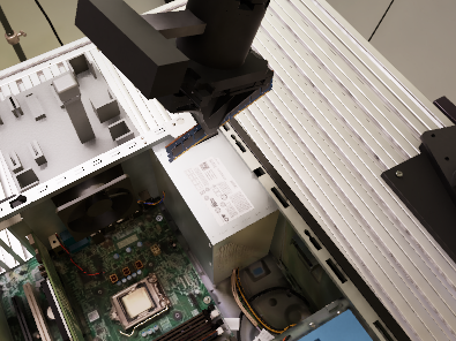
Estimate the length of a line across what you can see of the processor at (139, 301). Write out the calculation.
Physical span ≈ 3.7 cm
Endpoints: (123, 310), (149, 296)
Span in pixels = √((149 - 123)² + (310 - 296)²) = 30 px
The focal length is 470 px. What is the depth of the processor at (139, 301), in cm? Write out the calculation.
Distance = focal length · physical span / span in pixels = 470 · 3.7 / 30 = 58.0 cm
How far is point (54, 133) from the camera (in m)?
0.770
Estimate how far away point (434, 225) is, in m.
0.625
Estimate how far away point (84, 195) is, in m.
0.534
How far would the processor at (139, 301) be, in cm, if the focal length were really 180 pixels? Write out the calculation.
Distance = focal length · physical span / span in pixels = 180 · 3.7 / 30 = 22.2 cm
